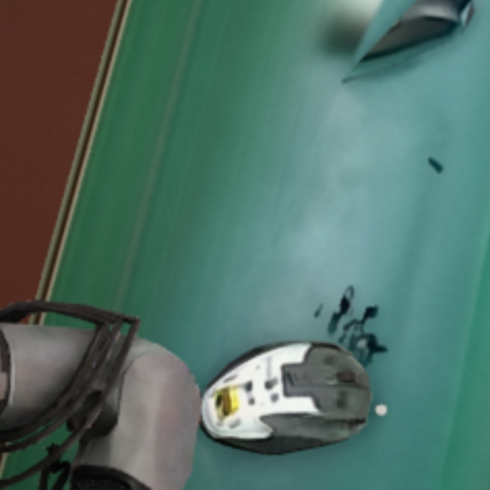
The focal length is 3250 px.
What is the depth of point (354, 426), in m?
2.21
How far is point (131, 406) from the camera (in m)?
2.01
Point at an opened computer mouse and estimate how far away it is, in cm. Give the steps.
Position in the image: (280, 418)
Opposite edges: (285, 341), (285, 452)
Size in pixels = 452 - 341 = 111 px
True size ~ 7.6 cm
Depth = focal length * true size / size in pixels = 3250 * 7.6 / 111 = 222.5 cm
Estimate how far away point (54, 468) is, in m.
2.05
